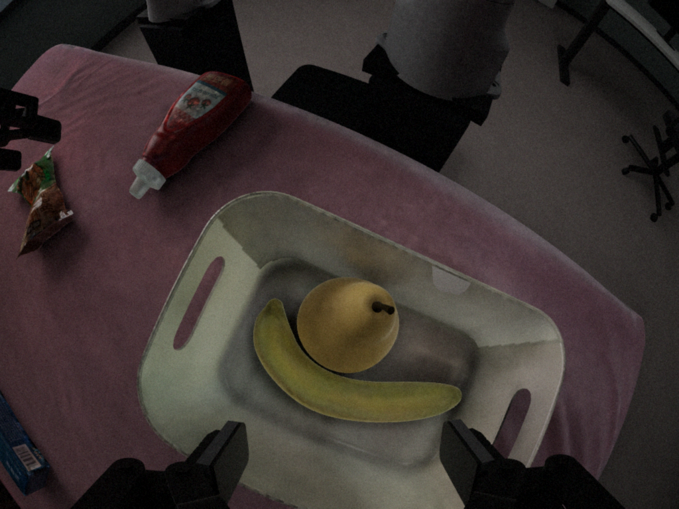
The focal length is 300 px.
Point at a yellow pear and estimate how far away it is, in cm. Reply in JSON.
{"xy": [342, 331], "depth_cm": 17.1}
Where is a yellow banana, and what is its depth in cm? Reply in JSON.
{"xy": [330, 395], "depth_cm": 20.5}
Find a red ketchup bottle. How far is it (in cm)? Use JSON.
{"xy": [215, 93], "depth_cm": 27.6}
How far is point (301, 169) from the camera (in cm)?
29.7
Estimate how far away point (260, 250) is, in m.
0.232
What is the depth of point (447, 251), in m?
0.280
